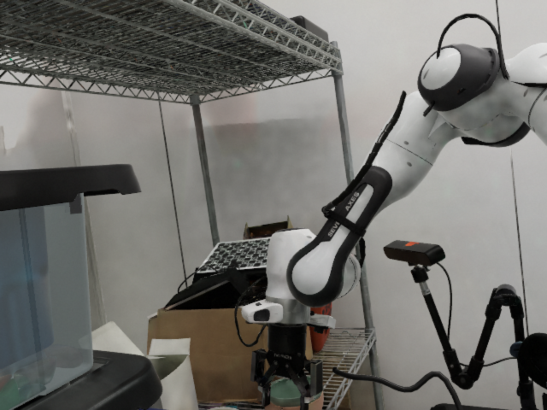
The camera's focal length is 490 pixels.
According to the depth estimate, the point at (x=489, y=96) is 0.72 m from the camera.
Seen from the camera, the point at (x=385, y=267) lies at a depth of 1.57 m.
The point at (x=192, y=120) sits 1.76 m from the camera.
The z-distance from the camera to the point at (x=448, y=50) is 0.73 m.
